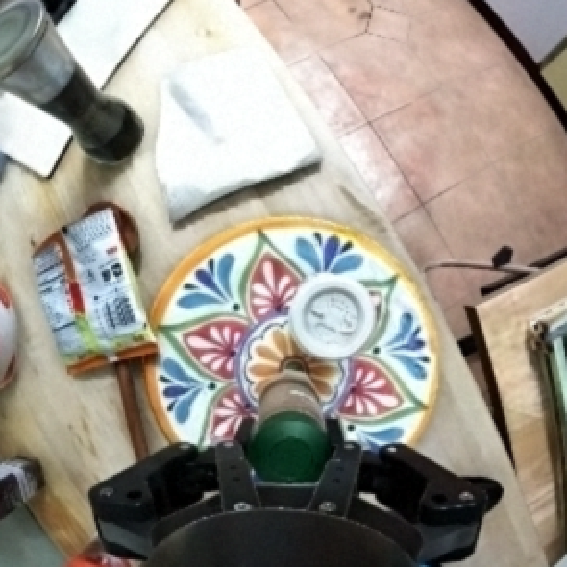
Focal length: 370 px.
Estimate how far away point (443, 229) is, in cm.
126.3
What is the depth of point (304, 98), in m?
0.34
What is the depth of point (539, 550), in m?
0.33
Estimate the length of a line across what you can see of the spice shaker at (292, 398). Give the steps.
Actual span ~ 4.2 cm
Endpoints: (257, 400), (320, 398)
Apparent span = sqrt((320 - 257)**2 + (400 - 398)**2) = 63 px
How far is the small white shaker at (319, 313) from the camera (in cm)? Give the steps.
Actual span ~ 5.0 cm
Endpoints: (290, 305), (374, 330)
Apparent span = sqrt((374 - 290)**2 + (330 - 305)**2) = 88 px
Depth = focal length * actual span / apparent span = 370 * 5.0 / 88 = 21.0 cm
